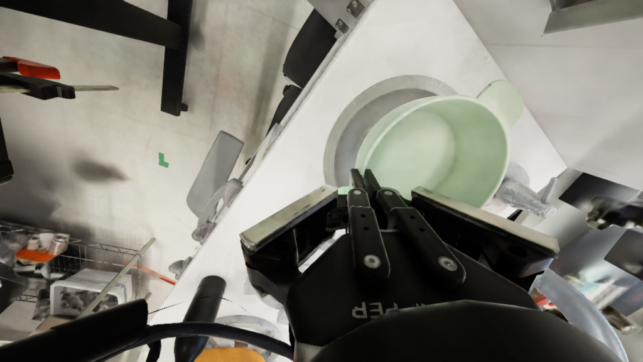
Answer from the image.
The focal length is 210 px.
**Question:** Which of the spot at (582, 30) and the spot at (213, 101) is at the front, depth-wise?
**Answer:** The spot at (582, 30).

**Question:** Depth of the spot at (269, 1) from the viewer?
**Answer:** About 33.5 inches.

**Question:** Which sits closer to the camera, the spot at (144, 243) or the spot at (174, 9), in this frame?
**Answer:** The spot at (174, 9).

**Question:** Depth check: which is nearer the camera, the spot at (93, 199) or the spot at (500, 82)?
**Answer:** The spot at (500, 82).

